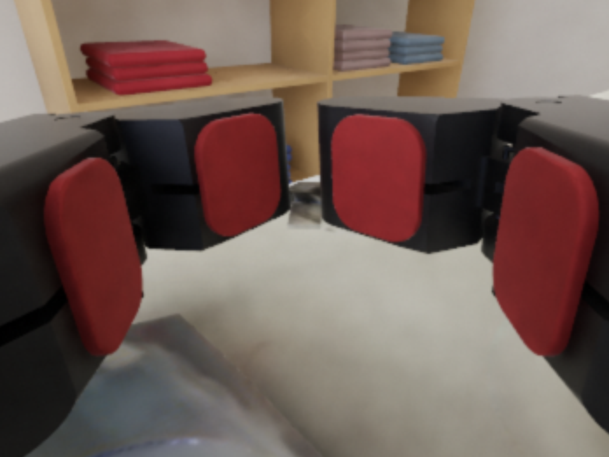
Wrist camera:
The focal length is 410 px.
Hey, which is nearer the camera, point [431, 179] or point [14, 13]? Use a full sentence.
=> Between point [431, 179] and point [14, 13], the one that comes first in depth is point [431, 179].
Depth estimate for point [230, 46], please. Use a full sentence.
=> The range from the camera to point [230, 46] is 175 centimeters.
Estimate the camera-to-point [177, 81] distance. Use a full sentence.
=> The distance between the lens and point [177, 81] is 131 centimeters.
